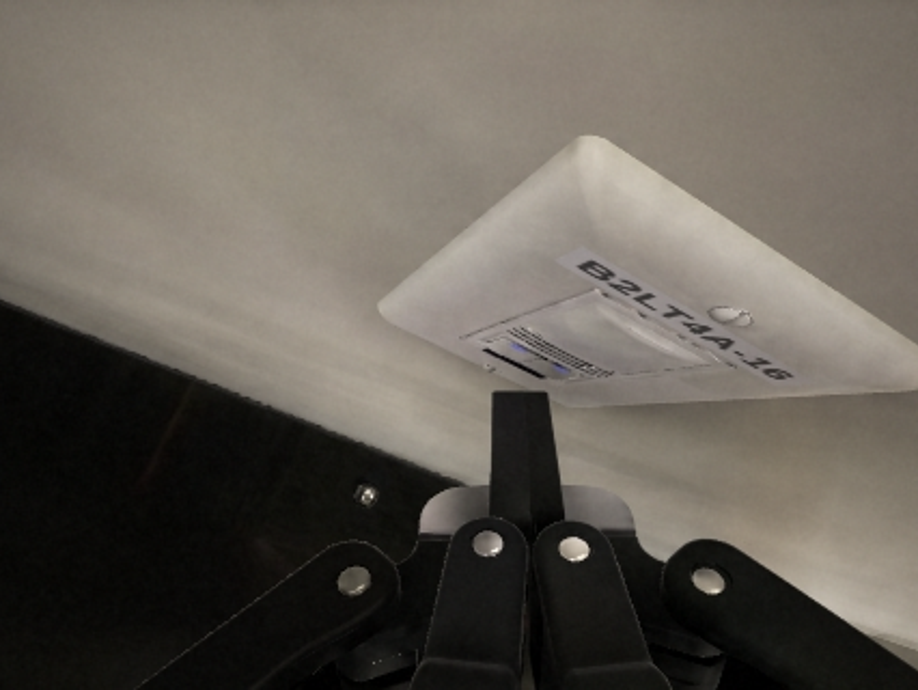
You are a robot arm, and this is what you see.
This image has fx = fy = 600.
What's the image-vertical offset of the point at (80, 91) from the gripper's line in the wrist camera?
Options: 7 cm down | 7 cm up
7 cm up
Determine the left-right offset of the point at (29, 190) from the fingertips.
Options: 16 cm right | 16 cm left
16 cm left
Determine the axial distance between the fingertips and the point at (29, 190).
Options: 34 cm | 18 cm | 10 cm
10 cm
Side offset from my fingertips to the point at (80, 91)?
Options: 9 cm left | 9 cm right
9 cm left
